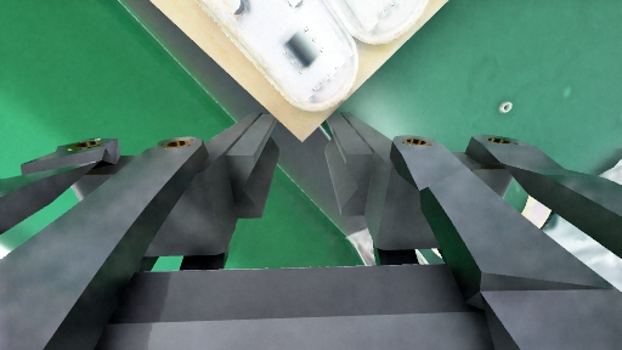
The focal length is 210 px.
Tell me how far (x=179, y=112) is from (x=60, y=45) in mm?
70

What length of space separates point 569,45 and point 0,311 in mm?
209

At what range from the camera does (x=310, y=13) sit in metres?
0.075

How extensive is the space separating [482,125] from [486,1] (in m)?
0.066

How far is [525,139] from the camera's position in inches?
5.39

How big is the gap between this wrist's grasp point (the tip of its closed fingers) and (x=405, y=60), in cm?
7.2

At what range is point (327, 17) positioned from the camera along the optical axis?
0.250 ft

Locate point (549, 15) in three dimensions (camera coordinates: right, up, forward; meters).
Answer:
(0.125, 0.084, 0.108)

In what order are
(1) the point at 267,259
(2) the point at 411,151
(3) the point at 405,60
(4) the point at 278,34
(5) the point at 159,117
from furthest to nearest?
(1) the point at 267,259
(5) the point at 159,117
(3) the point at 405,60
(4) the point at 278,34
(2) the point at 411,151

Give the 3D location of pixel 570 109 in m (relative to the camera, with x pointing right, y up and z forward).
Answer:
(0.163, 0.041, 0.130)

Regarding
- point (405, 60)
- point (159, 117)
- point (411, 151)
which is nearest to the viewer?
point (411, 151)

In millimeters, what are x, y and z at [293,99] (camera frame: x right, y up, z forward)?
(-8, 34, 91)

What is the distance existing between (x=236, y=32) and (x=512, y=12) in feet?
0.458

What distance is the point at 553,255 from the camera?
18 millimetres

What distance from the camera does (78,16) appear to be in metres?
0.115

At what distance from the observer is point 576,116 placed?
131mm

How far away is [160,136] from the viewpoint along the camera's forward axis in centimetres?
14.5

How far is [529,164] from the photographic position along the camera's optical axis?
3.9 centimetres

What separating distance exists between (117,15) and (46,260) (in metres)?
0.161

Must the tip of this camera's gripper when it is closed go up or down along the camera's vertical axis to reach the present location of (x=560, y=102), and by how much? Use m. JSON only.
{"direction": "up", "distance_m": 0.024}

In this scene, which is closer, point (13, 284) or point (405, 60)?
point (13, 284)

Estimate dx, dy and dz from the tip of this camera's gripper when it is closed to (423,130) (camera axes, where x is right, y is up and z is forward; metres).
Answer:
(0.077, 0.008, 0.024)

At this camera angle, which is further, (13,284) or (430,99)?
(430,99)

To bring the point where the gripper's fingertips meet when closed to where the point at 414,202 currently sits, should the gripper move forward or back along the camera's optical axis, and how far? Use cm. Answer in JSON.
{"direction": "back", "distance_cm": 6.0}

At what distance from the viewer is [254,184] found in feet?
0.221

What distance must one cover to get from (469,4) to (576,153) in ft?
0.431
